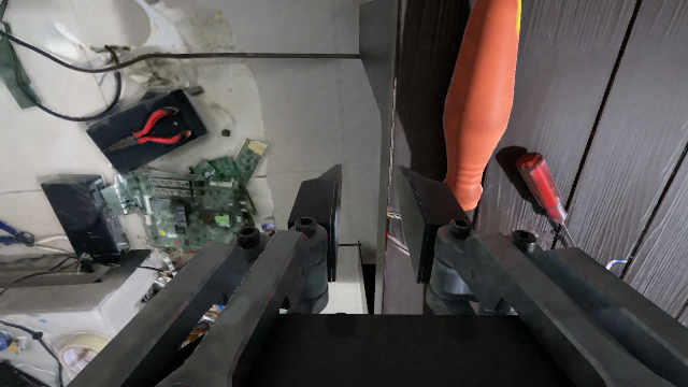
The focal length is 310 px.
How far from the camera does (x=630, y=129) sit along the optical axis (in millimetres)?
175

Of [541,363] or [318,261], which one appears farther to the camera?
[318,261]

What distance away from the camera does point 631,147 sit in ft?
0.589

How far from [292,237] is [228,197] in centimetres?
54.6

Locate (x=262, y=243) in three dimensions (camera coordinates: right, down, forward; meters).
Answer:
(-0.019, 0.011, 0.071)

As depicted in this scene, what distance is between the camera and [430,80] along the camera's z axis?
6.53 inches

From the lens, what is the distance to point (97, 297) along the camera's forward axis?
54.8 cm

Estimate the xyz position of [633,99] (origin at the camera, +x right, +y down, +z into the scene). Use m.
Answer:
(0.156, -0.051, 0.168)

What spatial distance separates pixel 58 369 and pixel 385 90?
0.788m

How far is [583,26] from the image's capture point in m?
0.153

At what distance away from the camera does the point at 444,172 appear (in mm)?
189

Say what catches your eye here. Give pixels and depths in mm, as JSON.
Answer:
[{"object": "red handled pliers", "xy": [175, 140], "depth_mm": 496}, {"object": "green circuit board", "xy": [201, 199], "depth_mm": 576}, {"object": "long orange handled screwdriver", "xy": [481, 62], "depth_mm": 135}, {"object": "red screwdriver", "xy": [533, 174], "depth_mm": 174}]

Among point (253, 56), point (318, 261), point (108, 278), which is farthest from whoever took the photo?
point (108, 278)

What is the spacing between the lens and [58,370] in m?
0.590

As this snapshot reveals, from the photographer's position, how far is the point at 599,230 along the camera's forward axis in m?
0.205

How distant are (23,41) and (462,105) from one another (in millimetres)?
677

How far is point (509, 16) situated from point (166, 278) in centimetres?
74.3

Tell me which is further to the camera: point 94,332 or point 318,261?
point 94,332
